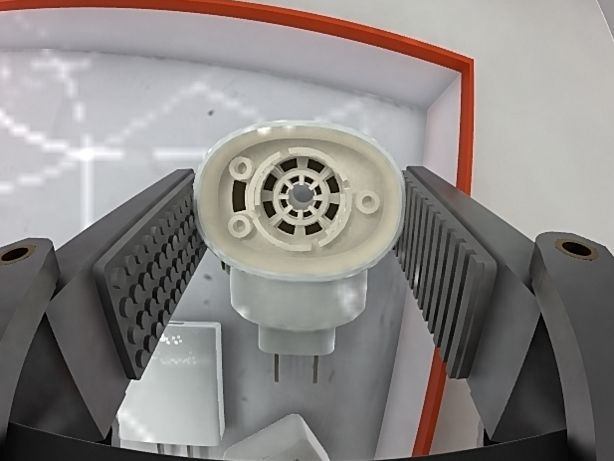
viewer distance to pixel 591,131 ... 19.9 centimeters
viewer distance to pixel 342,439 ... 15.5 centimeters
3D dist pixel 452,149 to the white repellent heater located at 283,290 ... 9.4 centimeters
